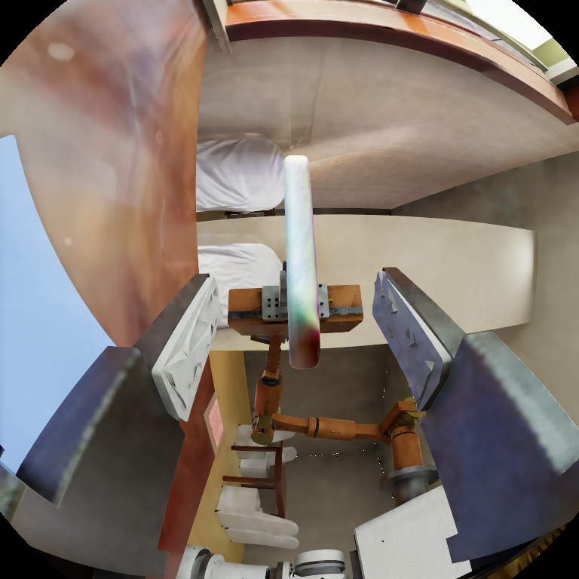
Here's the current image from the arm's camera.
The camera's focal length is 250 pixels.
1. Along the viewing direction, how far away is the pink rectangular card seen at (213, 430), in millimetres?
535 mm
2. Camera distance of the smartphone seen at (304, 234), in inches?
3.4 in
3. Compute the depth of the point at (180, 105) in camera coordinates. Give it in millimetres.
377 mm
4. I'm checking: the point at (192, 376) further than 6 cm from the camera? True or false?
False
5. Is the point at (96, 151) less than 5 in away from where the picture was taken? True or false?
False
